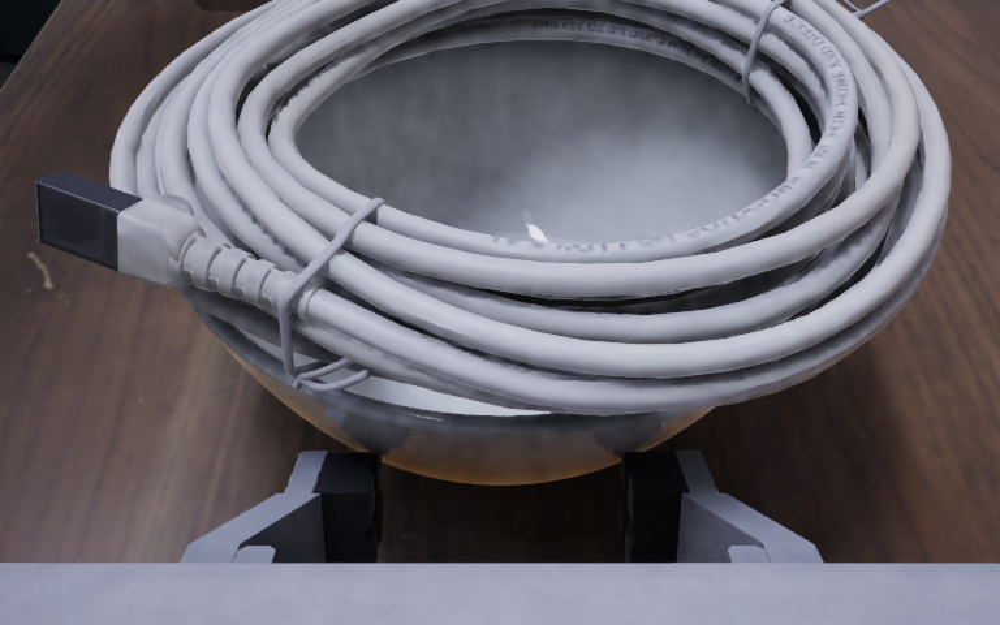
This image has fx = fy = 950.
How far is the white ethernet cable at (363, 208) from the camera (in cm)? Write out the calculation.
Physical size ≈ 14.7 cm
Edges: (36, 208), (947, 208)
Apparent size = 947 - 36 = 911 px
Depth = focal length · physical size / apparent size = 950 · 14.7 / 911 = 15.3 cm
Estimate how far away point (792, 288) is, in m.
0.14
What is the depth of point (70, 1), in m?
0.42
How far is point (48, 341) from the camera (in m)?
0.27
